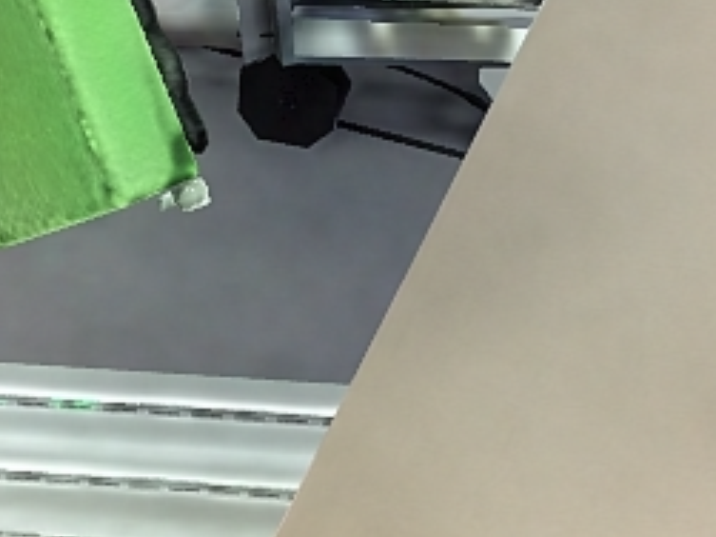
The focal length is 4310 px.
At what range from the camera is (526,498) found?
61.4cm

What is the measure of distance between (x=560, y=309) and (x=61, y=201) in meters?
0.34

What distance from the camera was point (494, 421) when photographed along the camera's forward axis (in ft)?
2.08

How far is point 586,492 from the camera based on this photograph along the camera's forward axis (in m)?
0.61

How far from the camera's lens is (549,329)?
2.145 feet

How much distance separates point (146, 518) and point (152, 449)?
2.7cm

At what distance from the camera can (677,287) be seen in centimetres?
66.1

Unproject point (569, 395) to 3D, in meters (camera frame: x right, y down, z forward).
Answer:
(0.031, 0.019, 0.637)

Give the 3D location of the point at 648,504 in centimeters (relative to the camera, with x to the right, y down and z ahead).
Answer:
(4.1, 3.3, 60.9)

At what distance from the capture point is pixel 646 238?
67.5 cm

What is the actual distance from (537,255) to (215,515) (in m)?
0.22

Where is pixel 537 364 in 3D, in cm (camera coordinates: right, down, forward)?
(2.7, 1.4, 64.5)

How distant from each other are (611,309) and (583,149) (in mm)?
52

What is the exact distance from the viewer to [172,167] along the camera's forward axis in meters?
0.32

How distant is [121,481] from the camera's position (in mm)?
898

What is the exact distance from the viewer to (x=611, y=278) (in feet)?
2.18
